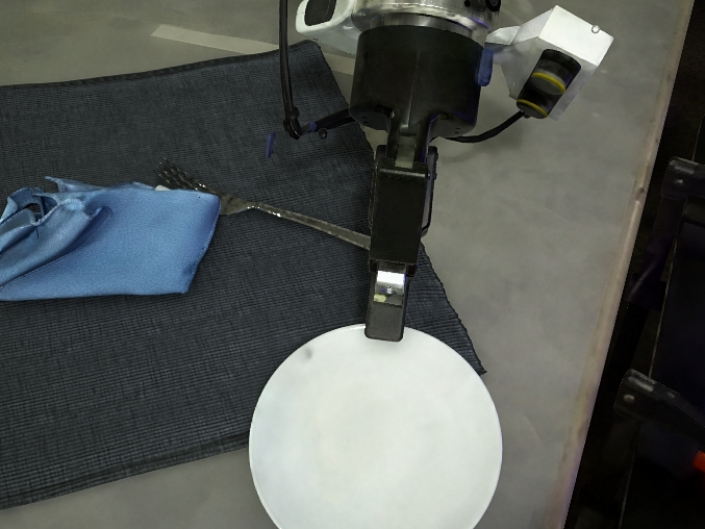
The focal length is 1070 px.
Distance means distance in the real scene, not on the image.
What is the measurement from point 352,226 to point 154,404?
0.710 feet

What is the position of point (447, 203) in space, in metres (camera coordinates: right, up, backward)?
(0.075, 0.048, -0.842)

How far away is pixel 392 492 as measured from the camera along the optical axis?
587mm

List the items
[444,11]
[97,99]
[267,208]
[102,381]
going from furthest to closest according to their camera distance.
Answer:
[97,99], [267,208], [102,381], [444,11]

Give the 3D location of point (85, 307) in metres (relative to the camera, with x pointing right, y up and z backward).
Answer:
(-0.185, -0.030, -0.741)

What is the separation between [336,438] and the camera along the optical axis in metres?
0.60

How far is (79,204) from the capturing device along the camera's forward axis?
710 millimetres

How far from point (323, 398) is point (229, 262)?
20.1cm

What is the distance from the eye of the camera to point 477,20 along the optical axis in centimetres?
60.0

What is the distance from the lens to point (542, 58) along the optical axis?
23.31 inches

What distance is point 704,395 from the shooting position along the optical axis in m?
0.74

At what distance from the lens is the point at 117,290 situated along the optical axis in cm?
74.0

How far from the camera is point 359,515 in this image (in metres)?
0.58

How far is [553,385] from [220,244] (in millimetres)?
263

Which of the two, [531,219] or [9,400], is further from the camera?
[531,219]

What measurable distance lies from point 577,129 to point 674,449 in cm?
32.0

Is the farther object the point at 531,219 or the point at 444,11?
the point at 531,219

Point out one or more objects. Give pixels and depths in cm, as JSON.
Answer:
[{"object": "fork", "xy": [229, 209], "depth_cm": 81.6}, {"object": "blue cloth napkin", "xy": [61, 241], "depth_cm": 70.5}]
